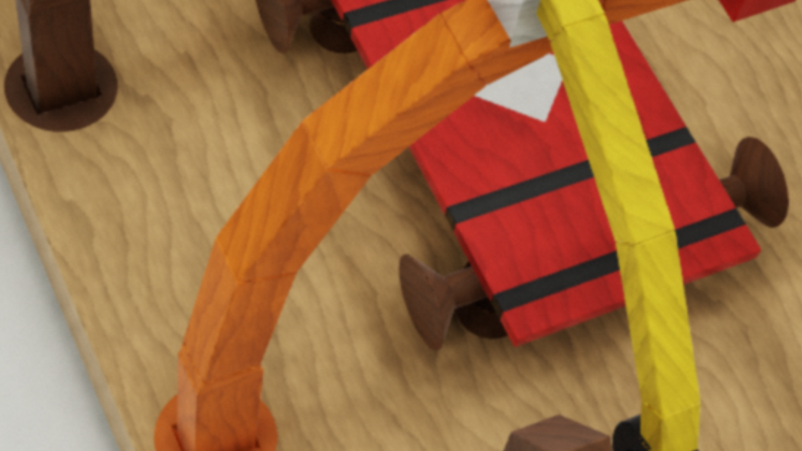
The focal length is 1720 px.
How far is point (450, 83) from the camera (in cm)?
29.3
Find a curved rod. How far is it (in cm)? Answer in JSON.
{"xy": [663, 437], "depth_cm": 29.8}
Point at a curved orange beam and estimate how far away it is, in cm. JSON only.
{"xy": [232, 297], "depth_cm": 32.6}
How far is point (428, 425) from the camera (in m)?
0.402
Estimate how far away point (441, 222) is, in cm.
42.9
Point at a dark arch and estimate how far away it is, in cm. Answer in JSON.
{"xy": [65, 13], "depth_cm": 40.0}
